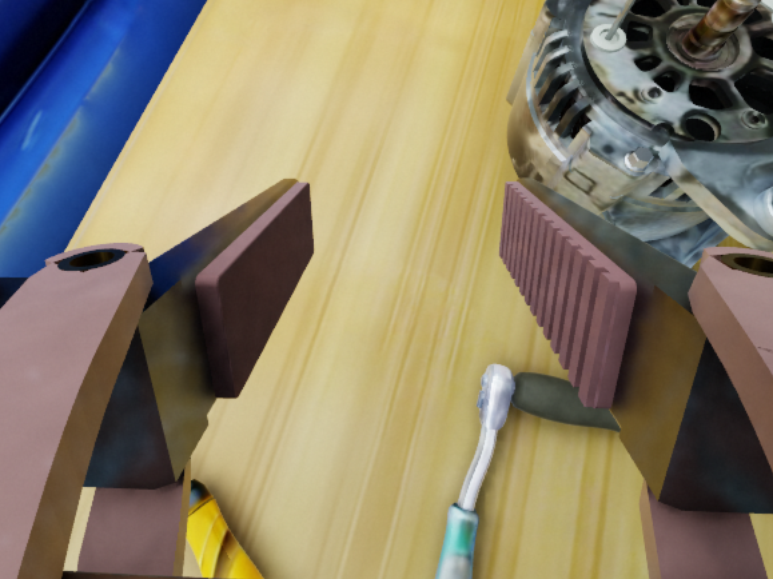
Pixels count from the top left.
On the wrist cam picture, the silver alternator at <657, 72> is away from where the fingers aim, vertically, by 1.5 in up.
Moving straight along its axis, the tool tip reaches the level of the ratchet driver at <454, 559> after 2.1 in.
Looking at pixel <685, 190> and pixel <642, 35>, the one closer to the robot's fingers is pixel <685, 190>.
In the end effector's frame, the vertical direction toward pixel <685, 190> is down.
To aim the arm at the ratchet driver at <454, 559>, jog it 1.2 in right and 8.4 in down.
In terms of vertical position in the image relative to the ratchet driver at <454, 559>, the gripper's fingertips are further up.
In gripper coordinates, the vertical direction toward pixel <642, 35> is up.
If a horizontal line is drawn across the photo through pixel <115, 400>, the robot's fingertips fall above it.
